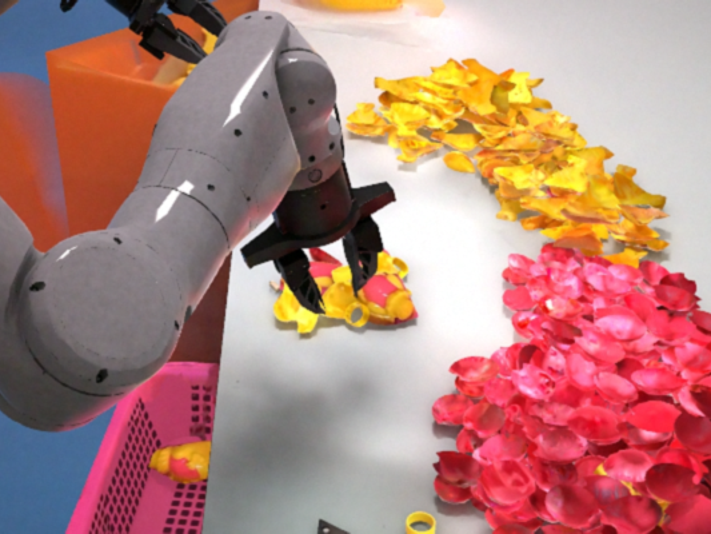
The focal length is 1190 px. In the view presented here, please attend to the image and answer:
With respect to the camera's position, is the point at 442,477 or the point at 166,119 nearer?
the point at 166,119

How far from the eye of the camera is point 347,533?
1.002 metres

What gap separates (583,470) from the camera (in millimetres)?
1006

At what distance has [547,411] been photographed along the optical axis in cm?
105.2

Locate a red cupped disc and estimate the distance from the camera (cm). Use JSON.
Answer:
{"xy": [702, 437], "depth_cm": 100.8}

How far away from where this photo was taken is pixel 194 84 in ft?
2.917

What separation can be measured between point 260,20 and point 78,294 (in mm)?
318

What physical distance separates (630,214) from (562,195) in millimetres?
86

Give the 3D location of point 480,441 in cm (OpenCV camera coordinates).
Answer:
(11.5, 16.0, 109.1)

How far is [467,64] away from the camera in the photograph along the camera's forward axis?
1.689 m

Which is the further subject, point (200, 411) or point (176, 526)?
point (200, 411)

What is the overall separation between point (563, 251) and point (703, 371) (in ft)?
1.029

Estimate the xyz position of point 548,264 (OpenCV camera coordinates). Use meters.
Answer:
(0.212, -0.002, 1.303)

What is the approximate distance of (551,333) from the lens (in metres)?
1.124

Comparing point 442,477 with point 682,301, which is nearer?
point 442,477

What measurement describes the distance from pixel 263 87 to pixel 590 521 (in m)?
0.434

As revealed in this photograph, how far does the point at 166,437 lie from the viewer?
133.0 centimetres

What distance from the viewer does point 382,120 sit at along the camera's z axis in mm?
1613
